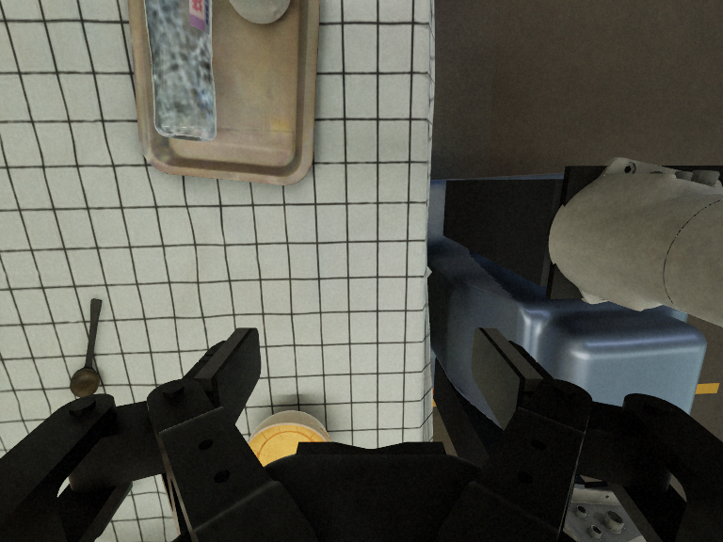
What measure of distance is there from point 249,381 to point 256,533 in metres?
0.081

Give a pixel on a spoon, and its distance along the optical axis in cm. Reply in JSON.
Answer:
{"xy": [86, 379], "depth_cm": 43.1}

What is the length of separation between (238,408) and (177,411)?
1.33 inches

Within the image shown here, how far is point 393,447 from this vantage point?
0.069 m

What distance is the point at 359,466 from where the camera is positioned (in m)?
0.063

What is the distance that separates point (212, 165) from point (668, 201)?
464 millimetres

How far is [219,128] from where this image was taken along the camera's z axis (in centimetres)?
36.2

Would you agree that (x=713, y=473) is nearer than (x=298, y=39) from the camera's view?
Yes

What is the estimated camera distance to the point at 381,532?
2.01 inches

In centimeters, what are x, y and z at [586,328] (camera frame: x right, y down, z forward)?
(32.2, 8.3, 46.5)

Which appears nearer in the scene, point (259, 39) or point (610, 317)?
point (259, 39)

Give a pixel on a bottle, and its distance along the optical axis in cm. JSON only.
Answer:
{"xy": [193, 79], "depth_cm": 30.6}

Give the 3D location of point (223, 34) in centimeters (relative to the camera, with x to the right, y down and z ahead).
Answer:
(-14.3, -24.6, 33.9)

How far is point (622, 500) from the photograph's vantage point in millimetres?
79

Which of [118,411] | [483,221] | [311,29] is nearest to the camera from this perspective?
[118,411]

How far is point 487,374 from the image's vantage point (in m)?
0.115

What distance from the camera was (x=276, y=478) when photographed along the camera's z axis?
0.198 feet

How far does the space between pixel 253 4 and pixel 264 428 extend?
454 mm

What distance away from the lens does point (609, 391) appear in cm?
45.7
